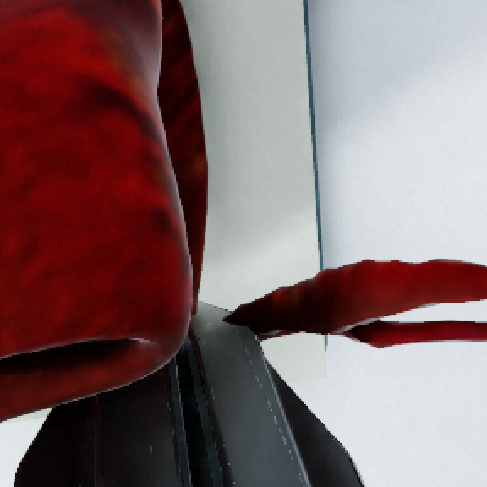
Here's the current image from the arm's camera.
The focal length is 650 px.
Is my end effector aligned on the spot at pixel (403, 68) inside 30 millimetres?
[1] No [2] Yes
1
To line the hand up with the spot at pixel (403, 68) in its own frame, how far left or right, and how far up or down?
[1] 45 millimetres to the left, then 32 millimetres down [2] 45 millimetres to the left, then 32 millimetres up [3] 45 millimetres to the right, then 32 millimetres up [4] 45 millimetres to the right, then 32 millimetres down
3
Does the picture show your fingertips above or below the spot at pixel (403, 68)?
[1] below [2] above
1
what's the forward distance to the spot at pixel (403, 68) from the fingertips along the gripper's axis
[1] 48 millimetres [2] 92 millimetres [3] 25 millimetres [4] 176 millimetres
3
